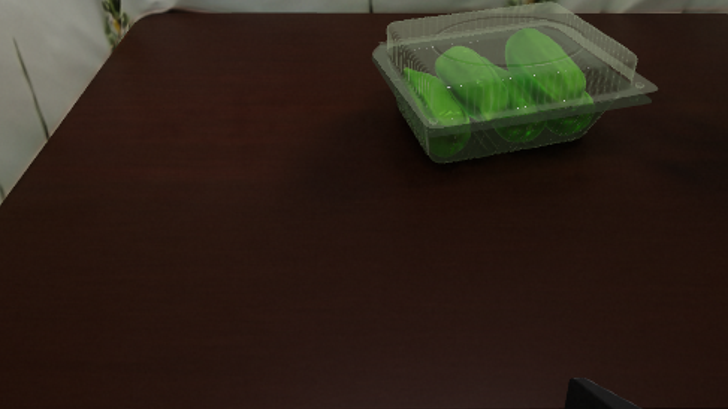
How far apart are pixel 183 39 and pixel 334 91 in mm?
245

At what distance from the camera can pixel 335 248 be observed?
41.7 centimetres

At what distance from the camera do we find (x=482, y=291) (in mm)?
385

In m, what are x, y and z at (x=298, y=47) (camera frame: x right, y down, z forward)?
(-0.086, -0.205, 0.678)

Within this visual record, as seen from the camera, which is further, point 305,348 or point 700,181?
point 700,181

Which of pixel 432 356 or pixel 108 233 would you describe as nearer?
pixel 432 356

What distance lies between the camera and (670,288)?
0.388 meters

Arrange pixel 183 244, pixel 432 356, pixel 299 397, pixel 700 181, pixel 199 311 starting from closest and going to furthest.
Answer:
pixel 299 397 < pixel 432 356 < pixel 199 311 < pixel 183 244 < pixel 700 181

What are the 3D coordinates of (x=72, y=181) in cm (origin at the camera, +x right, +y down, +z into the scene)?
(-26.9, -2.1, 47.7)

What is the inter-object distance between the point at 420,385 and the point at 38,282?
29.5 cm

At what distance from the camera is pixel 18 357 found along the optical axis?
1.125ft

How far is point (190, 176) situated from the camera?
0.483 m

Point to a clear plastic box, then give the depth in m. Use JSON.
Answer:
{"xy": [438, 78], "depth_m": 0.433}

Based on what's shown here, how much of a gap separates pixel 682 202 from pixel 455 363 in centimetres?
27.5

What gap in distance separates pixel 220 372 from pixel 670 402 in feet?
0.944

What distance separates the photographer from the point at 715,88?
0.605 meters

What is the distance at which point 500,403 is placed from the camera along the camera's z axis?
12.60 inches

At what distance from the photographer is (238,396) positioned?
0.323 m
